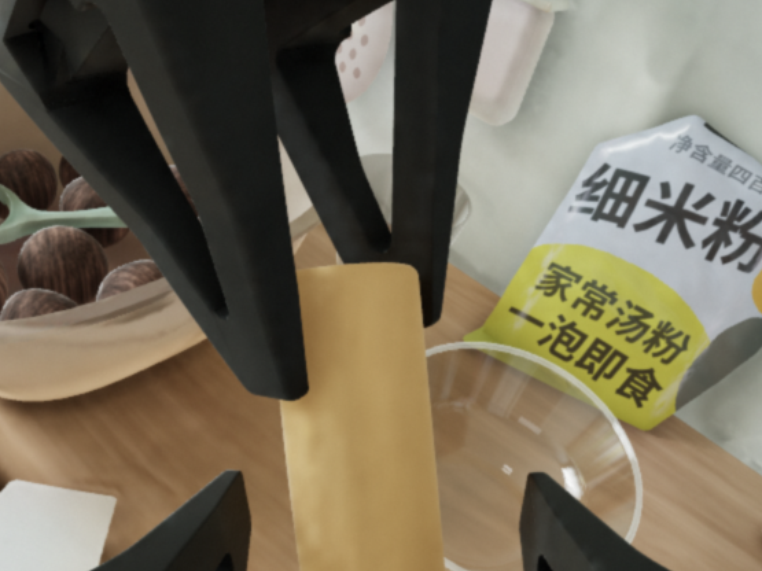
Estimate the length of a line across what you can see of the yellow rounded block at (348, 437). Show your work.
True span: about 2.4 cm
Edges: (284, 443), (432, 430)
Span in pixels = sqrt((432 - 284)^2 + (443 - 430)^2) = 149 px
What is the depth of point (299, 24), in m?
0.11
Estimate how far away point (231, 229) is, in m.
0.08
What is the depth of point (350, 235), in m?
0.12
